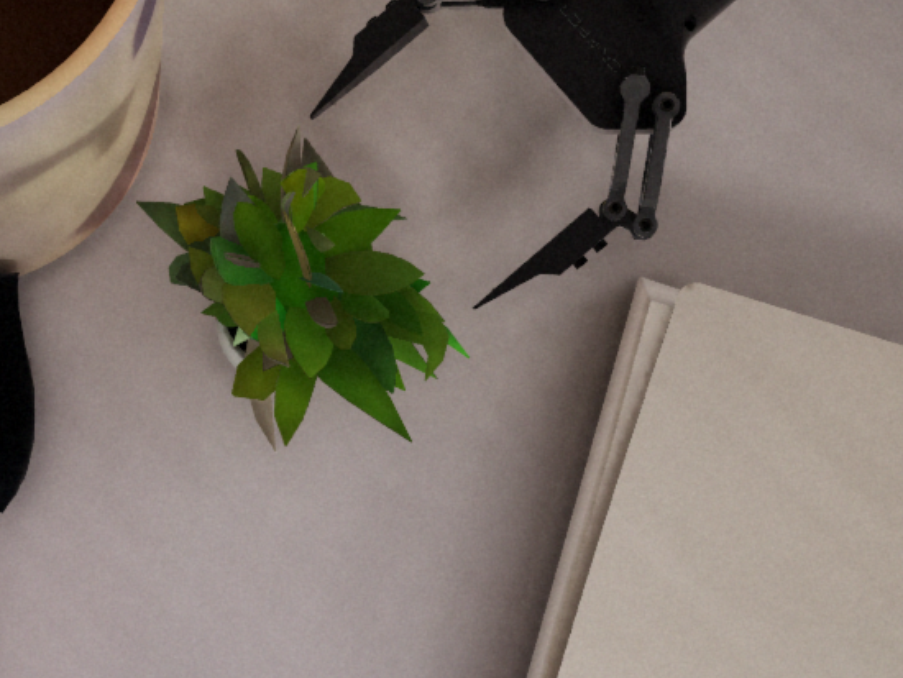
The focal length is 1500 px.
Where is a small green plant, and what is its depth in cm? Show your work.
Pixel: (281, 260)
Edges: (236, 149), (376, 419)
Span in the image = sqrt((376 - 236)^2 + (419 - 149)^2) = 304 px
Physical span: about 11.1 cm
Depth = focal length * physical span / span in the image = 1500 * 11.1 / 304 = 54.8 cm
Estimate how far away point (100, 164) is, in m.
0.550
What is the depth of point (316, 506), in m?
0.619
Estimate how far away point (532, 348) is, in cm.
63.8
